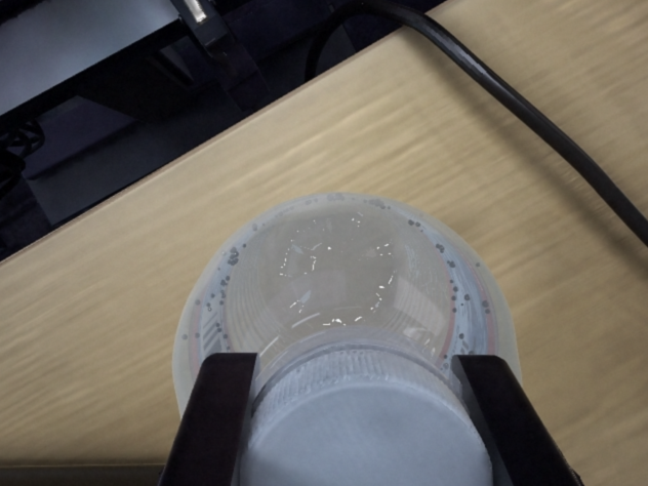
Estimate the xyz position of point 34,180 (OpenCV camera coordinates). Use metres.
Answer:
(-0.516, -0.111, 0.979)

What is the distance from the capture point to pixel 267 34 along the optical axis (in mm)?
927

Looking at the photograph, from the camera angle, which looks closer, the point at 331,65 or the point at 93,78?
the point at 93,78

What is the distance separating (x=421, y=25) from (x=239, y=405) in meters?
0.202

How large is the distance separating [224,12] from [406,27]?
113 mm

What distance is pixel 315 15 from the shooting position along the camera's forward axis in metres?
0.924

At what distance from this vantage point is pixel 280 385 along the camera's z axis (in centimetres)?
6.1

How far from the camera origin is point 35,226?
1.068 m

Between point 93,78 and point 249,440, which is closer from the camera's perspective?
point 249,440

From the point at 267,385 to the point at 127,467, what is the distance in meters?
0.213

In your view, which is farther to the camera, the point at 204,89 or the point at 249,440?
the point at 204,89

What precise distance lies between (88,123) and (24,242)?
0.304m

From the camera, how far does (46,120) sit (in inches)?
41.34

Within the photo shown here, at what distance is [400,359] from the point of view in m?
0.062

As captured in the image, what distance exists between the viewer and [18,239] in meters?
1.071

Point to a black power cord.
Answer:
(436, 32)

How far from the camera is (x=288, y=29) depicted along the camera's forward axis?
926 millimetres

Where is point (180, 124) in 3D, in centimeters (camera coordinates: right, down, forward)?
(-25.3, -21.0, 97.3)
